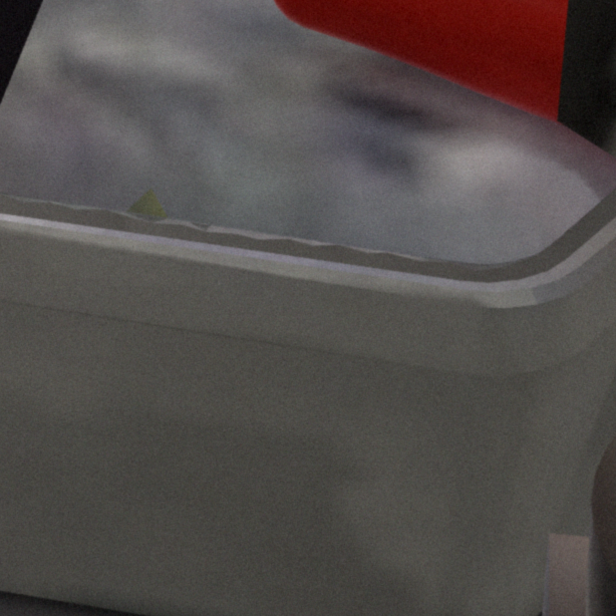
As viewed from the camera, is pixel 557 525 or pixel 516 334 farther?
pixel 557 525

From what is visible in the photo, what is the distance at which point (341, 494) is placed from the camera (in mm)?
791

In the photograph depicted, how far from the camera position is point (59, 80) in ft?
2.610

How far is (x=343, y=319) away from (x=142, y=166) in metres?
0.044

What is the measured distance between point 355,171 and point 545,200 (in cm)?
3.2

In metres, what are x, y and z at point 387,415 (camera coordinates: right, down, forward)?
(0.013, 0.018, 0.775)

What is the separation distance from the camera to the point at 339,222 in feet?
2.521

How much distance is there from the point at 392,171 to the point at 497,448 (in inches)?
1.92

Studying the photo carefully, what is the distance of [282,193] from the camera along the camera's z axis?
772mm

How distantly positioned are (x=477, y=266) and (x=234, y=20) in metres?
0.075

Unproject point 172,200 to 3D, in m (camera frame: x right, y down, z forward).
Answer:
(-0.022, -0.018, 0.774)

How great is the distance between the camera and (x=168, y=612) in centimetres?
82.2

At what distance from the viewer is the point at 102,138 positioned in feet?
2.568

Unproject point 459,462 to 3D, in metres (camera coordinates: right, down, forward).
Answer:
(0.025, 0.026, 0.779)

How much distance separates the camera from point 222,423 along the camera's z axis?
78.7 centimetres

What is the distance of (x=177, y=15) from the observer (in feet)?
2.664

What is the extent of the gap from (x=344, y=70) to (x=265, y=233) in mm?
36

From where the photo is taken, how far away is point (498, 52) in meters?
0.774

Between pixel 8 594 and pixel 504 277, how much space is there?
112 millimetres
